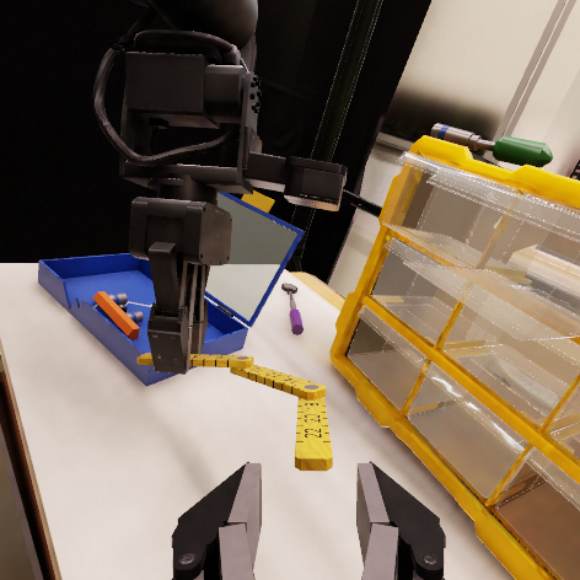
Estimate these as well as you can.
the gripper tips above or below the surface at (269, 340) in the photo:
Below
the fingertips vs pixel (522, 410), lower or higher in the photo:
Lower
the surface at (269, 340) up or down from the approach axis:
Down
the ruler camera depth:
22.6 centimetres
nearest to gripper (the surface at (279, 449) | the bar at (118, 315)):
The surface at (279, 449)
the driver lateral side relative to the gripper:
Right
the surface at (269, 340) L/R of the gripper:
Left
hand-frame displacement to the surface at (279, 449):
3.0 centimetres left, 9.1 centimetres down, 21.8 centimetres forward
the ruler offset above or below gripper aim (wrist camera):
0.3 centimetres up
